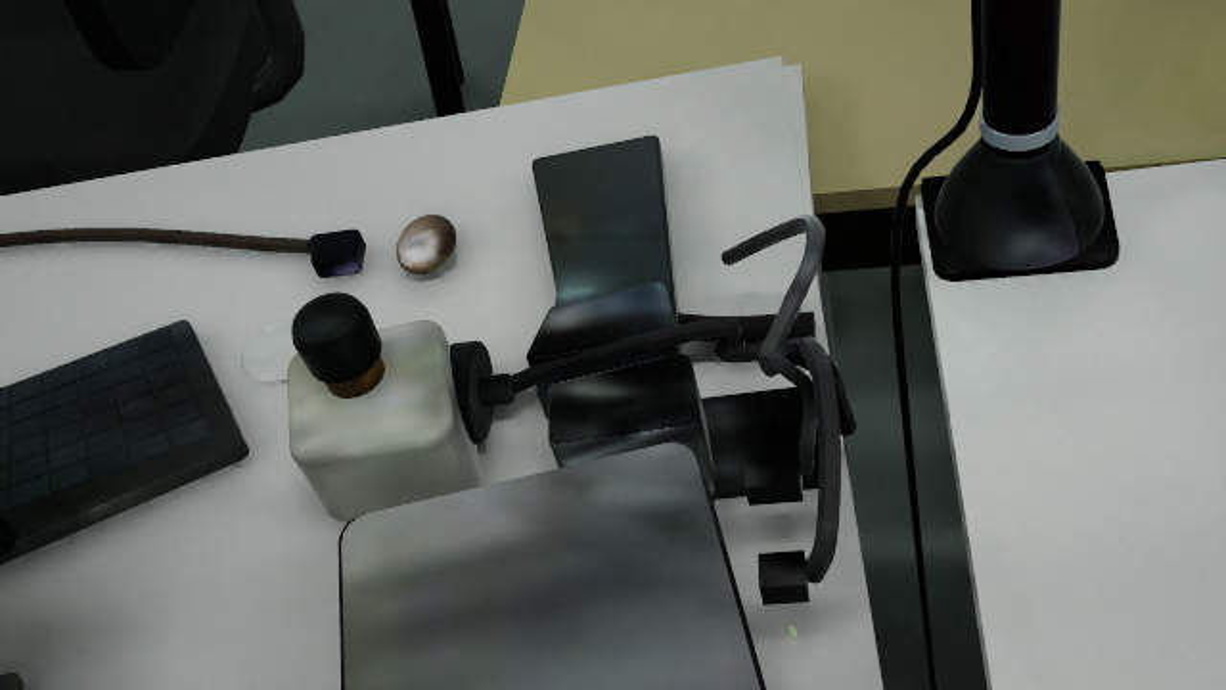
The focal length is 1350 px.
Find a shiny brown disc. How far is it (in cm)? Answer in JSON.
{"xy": [439, 234], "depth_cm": 69.0}
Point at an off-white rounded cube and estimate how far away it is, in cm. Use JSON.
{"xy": [351, 414], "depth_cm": 56.9}
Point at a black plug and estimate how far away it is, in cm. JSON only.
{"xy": [332, 248], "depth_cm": 70.3}
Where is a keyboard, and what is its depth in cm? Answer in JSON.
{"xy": [104, 464], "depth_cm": 63.0}
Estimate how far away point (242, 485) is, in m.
0.62
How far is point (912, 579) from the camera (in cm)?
134.5
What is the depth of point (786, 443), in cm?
55.3
